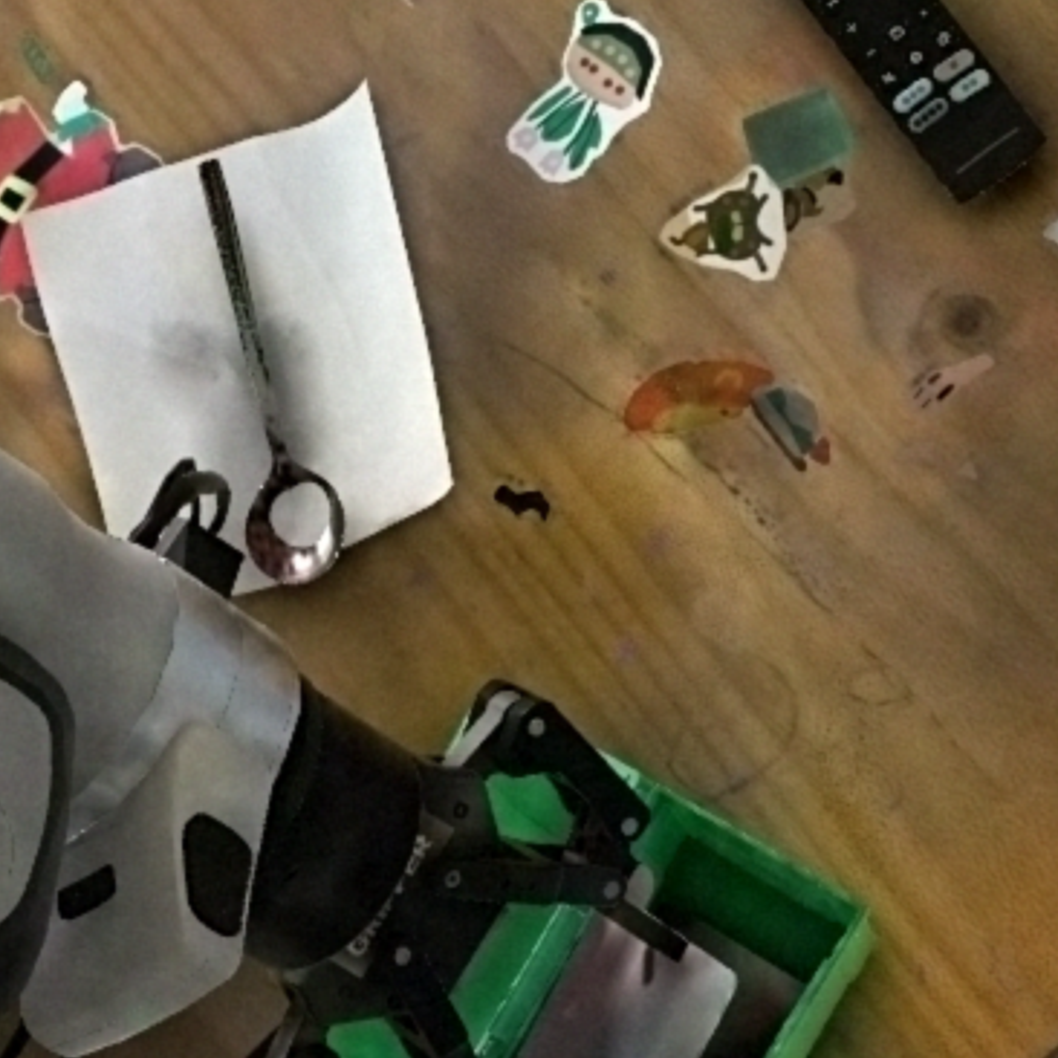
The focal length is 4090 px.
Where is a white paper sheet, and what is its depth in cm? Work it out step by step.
Position in the image: (328, 345)
Opposite edges: (72, 404), (418, 303)
Apparent size = sqrt((418 - 72)**2 + (404 - 303)**2) = 360 px
Physical size ~ 12.9 cm
Depth = focal length * physical size / apparent size = 4090 * 12.9 / 360 = 146.6 cm
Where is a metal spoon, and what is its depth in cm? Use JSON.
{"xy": [299, 570], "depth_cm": 137.3}
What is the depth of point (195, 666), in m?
1.077
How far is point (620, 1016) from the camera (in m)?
1.223
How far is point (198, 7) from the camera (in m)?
1.440
